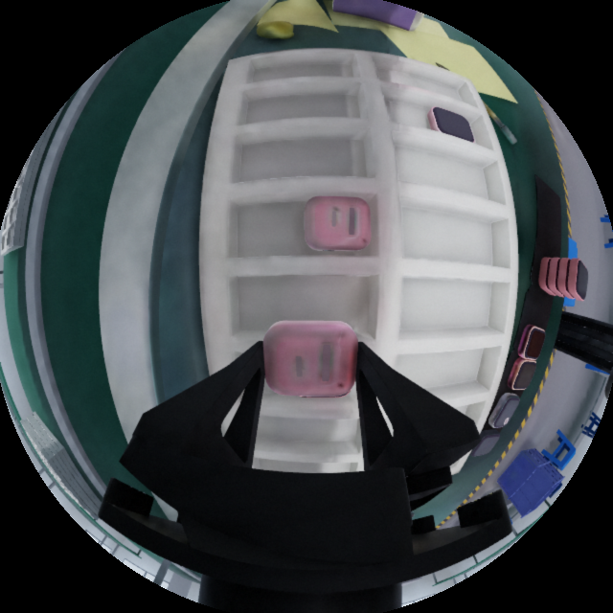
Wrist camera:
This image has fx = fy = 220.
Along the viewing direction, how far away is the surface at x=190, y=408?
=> 2.0 in
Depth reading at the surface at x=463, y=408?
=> 7.4 in
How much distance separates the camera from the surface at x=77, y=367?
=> 8.5 in
